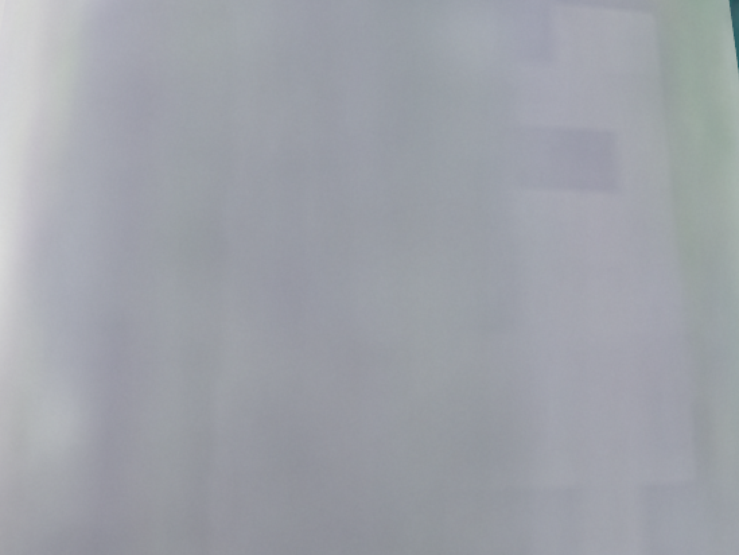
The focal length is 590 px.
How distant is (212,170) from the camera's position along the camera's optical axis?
20mm

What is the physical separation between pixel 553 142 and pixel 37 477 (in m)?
0.022

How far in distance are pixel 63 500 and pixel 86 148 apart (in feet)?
0.041

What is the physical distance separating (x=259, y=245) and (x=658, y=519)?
1.5 cm

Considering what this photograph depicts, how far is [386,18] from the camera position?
0.064 feet

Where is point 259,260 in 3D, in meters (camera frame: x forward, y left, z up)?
(0.019, 0.004, 0.001)

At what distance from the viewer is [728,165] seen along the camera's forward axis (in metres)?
0.027

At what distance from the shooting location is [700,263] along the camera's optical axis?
0.92 inches

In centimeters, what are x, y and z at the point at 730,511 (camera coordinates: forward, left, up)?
(2.4, -1.2, -0.8)

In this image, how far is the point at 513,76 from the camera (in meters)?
0.021

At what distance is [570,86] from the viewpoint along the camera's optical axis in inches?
0.83

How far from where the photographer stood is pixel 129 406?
20 mm

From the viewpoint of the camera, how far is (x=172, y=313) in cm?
2.0

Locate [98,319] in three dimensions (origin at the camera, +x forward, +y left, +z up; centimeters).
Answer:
(2.1, 1.0, -0.1)

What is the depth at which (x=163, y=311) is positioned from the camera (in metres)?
0.020
